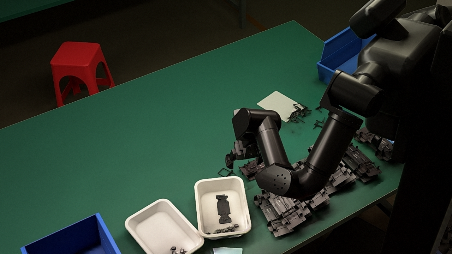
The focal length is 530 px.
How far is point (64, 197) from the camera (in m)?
2.057
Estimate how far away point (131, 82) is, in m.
2.585
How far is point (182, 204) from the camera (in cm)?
201.1
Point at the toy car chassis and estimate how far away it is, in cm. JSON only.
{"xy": [352, 151], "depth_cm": 211.2}
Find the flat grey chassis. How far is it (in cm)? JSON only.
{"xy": [223, 219], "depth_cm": 194.1}
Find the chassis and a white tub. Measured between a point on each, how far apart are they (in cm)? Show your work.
Chassis: pixel (290, 213), depth ~ 187.2 cm
White tub: pixel (236, 187), depth ~ 203.5 cm
Difference in the image plane ~ 20.2 cm
Depth difference = 203.5 - 187.2 = 16.3 cm
Total distance = sqrt(difference in the image plane**2 + depth difference**2) = sqrt(20.2**2 + 16.3**2) = 26.0 cm
